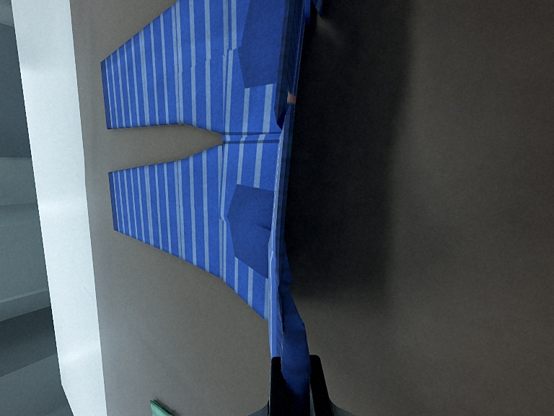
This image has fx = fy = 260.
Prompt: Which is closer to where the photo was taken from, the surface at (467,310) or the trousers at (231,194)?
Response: the surface at (467,310)

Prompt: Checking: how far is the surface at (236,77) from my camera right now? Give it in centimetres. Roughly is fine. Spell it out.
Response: twenty-two centimetres

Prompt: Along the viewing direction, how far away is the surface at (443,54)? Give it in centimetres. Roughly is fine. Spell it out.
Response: thirteen centimetres

